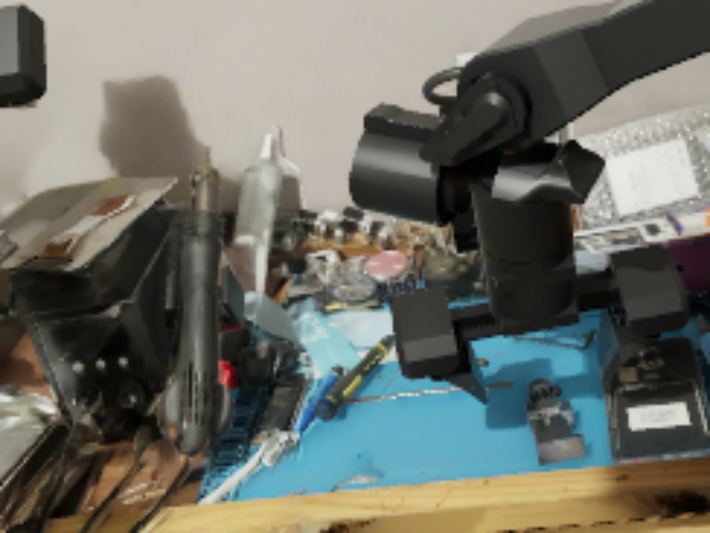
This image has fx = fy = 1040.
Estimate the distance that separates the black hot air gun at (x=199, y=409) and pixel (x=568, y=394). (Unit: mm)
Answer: 285 millimeters.
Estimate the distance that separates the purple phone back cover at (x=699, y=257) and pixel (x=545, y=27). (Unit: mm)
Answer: 419 millimeters.
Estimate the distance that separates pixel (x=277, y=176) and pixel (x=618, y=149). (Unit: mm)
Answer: 329 millimeters.
